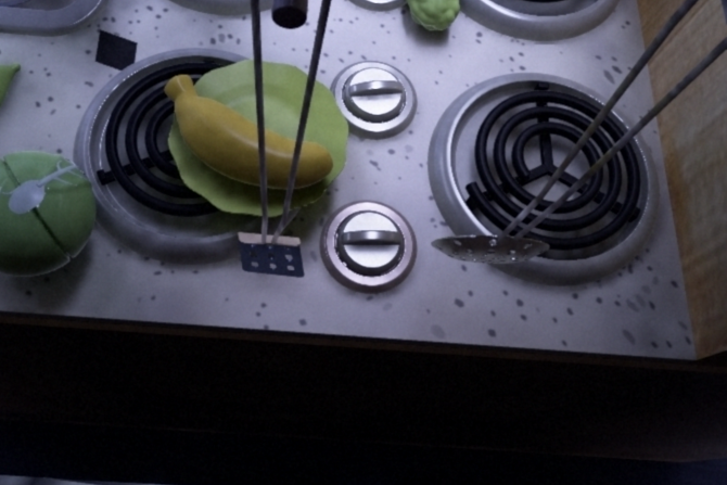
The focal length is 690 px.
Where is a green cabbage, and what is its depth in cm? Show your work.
Position in the image: (33, 191)
Endpoints: (26, 151), (26, 276)
Apparent span = 276 - 151 = 125 px
True span ≈ 6.4 cm
Depth = focal length * true span / apparent span = 690 * 6.4 / 125 = 35.3 cm
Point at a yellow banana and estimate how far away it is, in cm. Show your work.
Position in the image: (218, 144)
Endpoints: (197, 157), (232, 109)
Apparent span = sqrt((232 - 197)^2 + (157 - 109)^2) = 59 px
True span ≈ 3.1 cm
Depth = focal length * true span / apparent span = 690 * 3.1 / 59 = 36.3 cm
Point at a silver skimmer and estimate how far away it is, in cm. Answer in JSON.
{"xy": [515, 241], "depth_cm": 27.8}
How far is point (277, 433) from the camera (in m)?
0.842
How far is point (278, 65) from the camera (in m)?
0.400
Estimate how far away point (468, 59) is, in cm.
44.5
